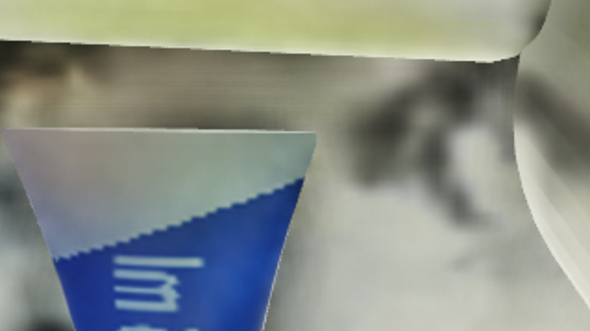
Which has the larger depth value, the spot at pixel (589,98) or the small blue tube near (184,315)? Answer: The small blue tube near (184,315).
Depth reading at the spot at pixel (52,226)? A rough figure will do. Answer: 14 centimeters.
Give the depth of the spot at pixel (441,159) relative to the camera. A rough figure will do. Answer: 15 centimeters.
